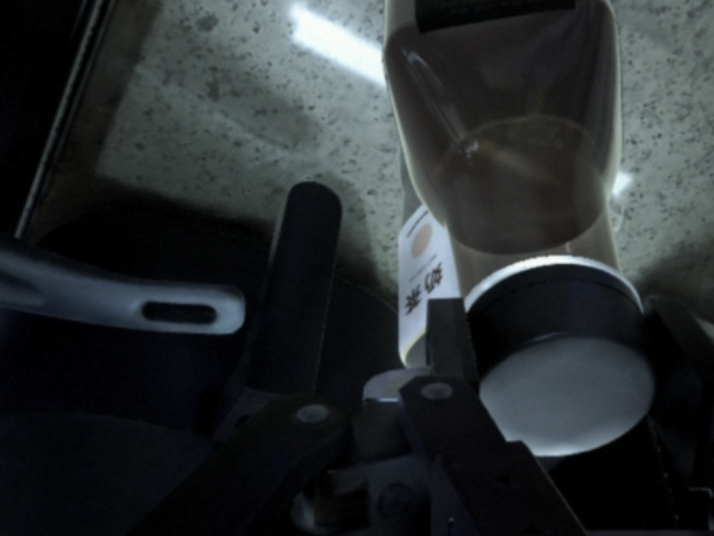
The arm brings its fingertips to the brown bottle near (504, 168) by translating the gripper 0.007 m left, 0.031 m up and 0.024 m forward.
The horizontal offset in the image from the tool tip to the pot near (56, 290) is 0.172 m left.
From the viewpoint of this photo, the pot is 0.333 m away.
